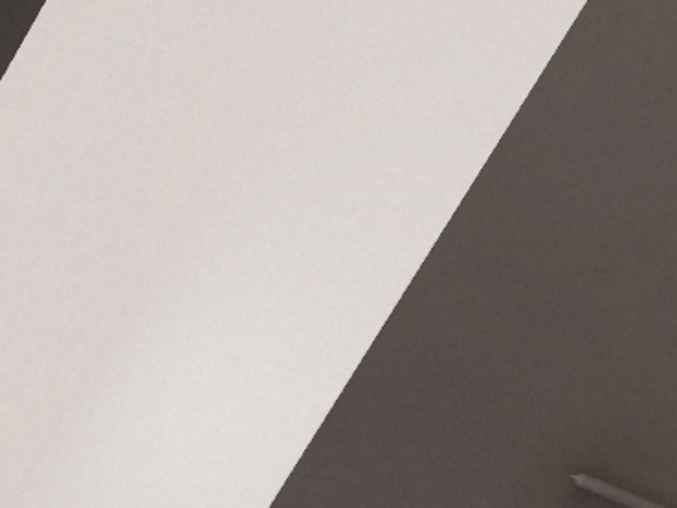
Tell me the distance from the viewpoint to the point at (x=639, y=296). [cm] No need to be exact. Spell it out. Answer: four hundred thirty-three centimetres
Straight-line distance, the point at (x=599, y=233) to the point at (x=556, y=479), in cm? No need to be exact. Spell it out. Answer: thirty-eight centimetres
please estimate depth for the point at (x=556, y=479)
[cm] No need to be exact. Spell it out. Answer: four hundred forty-three centimetres
